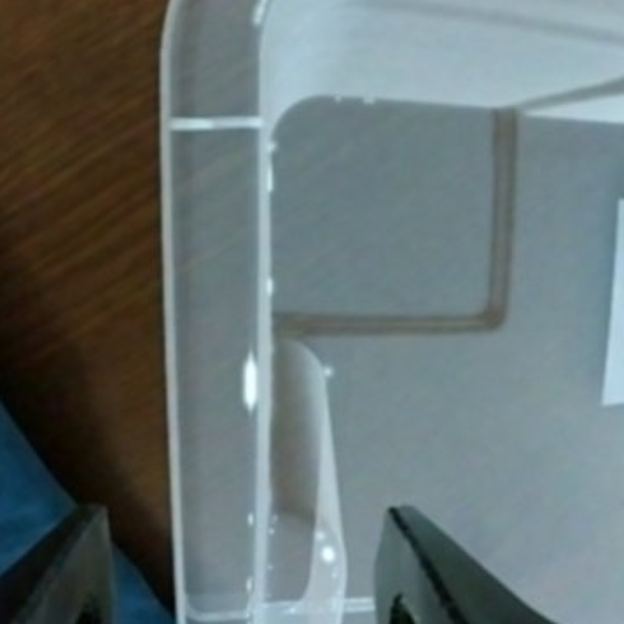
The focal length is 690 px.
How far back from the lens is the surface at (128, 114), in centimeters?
19.0 cm.
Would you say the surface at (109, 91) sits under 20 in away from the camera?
Yes.
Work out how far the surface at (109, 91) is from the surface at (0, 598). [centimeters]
16.0 cm.
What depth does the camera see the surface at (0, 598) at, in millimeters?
62 mm.
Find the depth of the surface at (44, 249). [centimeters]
19.6 cm.
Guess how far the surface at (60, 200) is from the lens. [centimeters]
19.3 cm.
